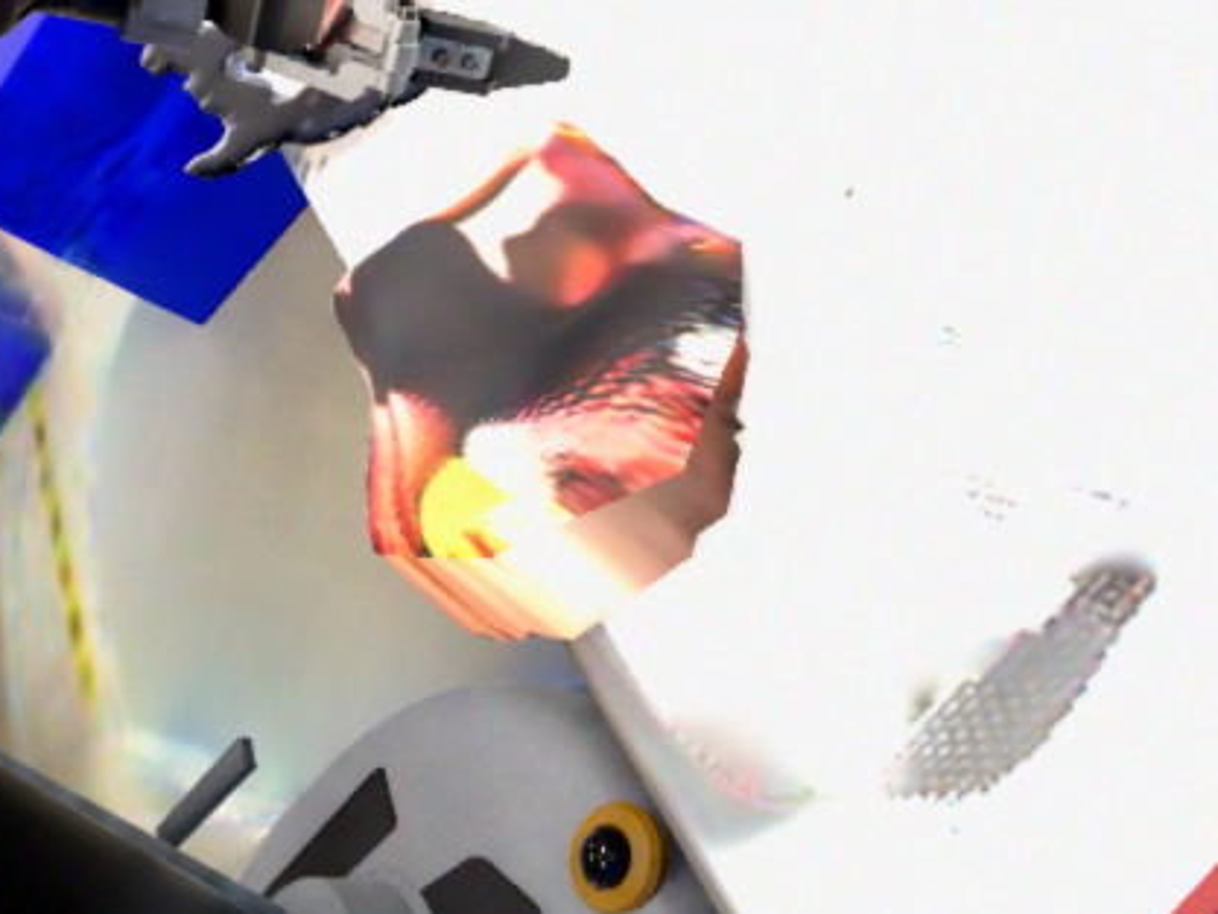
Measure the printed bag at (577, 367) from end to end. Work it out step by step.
True span ≈ 20.1 cm
Opposite edges: (370, 530), (738, 242)
Span in the image = √((738 - 370)² + (530 - 242)²) = 467 px
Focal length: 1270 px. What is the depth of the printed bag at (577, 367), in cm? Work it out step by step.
Distance from the camera = focal length · true span / span in the image = 1270 · 20.1 / 467 = 54.7 cm
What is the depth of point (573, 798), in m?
0.85
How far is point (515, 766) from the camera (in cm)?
89.7
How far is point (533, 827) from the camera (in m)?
0.86
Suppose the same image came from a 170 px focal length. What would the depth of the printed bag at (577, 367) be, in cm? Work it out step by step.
Distance from the camera = focal length · true span / span in the image = 170 · 20.1 / 467 = 7.3 cm
